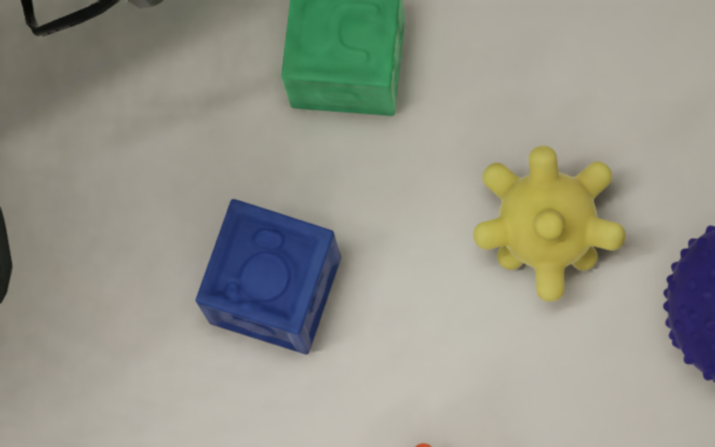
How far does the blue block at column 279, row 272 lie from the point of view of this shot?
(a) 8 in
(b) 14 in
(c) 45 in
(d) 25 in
(c)

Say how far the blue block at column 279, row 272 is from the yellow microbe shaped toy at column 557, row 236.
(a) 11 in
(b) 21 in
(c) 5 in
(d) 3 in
(c)

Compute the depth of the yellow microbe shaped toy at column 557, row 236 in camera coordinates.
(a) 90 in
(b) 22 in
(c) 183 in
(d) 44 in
(d)

